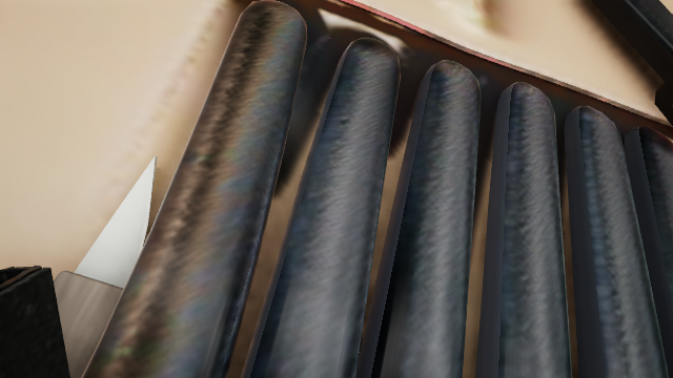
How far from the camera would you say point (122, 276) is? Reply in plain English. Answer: Looking through the camera, point (122, 276) is about 0.09 metres away.
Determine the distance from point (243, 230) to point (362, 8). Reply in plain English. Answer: In the real scene, point (243, 230) and point (362, 8) are separated by 0.11 metres, point to point.
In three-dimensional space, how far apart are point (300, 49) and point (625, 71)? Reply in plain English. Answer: The distance separating point (300, 49) and point (625, 71) is roughly 0.15 metres.
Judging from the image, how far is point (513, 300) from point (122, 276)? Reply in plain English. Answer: Going straight from point (513, 300) to point (122, 276) covers 0.10 metres.
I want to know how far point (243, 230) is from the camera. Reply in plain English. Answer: In camera coordinates, point (243, 230) has a depth of 0.09 metres.
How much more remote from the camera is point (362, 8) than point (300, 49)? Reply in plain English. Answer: The depth of point (362, 8) exceeds that of point (300, 49) by 0.03 metres.
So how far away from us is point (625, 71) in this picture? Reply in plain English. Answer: Relative to the camera, point (625, 71) sits at a depth of 0.18 metres.
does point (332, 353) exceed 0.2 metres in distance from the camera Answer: no
